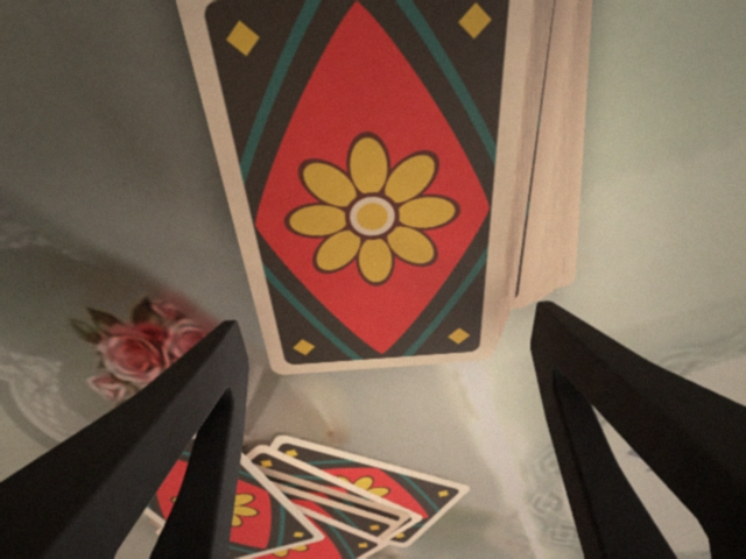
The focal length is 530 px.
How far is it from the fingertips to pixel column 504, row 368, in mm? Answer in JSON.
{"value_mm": 72}

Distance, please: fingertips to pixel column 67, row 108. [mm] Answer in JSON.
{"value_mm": 88}

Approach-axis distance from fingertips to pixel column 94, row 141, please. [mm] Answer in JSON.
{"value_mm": 32}

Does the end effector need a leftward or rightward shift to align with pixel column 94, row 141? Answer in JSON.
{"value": "left"}

